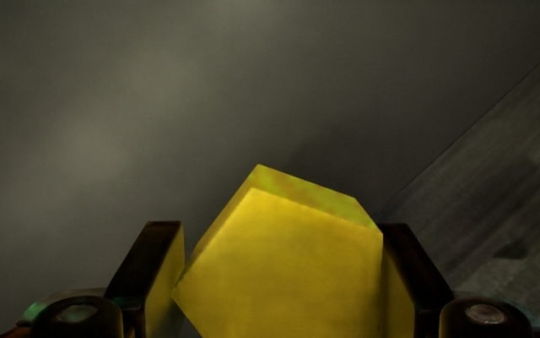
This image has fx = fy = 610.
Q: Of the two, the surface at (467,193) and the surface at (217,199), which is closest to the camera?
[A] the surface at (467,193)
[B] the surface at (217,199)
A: B
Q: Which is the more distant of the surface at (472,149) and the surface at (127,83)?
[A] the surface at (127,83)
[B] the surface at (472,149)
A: B
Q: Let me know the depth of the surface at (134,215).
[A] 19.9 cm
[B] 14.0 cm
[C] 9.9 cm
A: A
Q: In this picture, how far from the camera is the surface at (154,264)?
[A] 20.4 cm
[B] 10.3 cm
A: B
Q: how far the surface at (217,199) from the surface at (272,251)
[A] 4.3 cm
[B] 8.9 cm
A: B
